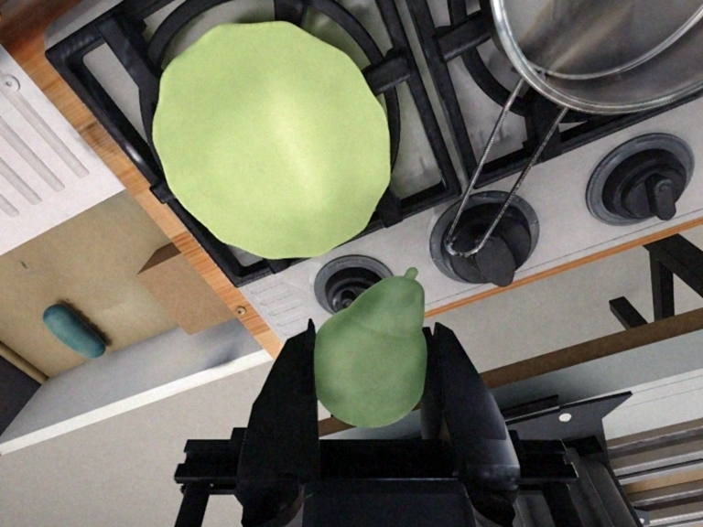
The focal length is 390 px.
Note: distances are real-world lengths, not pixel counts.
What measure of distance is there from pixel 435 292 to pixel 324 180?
105 mm

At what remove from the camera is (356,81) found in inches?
5.75

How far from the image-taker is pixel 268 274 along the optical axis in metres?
0.219

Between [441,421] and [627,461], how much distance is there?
35.2cm

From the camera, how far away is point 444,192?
0.627 ft

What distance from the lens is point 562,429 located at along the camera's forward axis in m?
0.306

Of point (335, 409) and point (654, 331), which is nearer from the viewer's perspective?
point (335, 409)

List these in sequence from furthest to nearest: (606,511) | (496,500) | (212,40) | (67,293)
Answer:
1. (67,293)
2. (606,511)
3. (212,40)
4. (496,500)

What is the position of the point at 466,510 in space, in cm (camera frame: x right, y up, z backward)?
(1.9, -4.0, -6.4)

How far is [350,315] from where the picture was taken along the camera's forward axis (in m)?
0.125

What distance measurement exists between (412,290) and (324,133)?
0.083 meters

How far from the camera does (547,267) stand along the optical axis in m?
0.228

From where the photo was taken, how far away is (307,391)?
0.356ft

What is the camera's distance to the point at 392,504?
6.4 cm

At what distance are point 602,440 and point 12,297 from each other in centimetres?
55.0

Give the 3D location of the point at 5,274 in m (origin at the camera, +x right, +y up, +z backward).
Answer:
(-0.328, -0.011, -0.372)

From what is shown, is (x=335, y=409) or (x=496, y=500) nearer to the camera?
(x=496, y=500)

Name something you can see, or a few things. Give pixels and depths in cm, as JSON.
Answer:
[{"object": "green pear", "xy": [378, 345], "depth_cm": 11.6}, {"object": "knob", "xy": [661, 184], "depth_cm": 17.5}, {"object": "yellow green plate", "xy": [255, 144], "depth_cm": 16.8}, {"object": "teal capsule", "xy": [57, 316], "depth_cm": 37.1}]
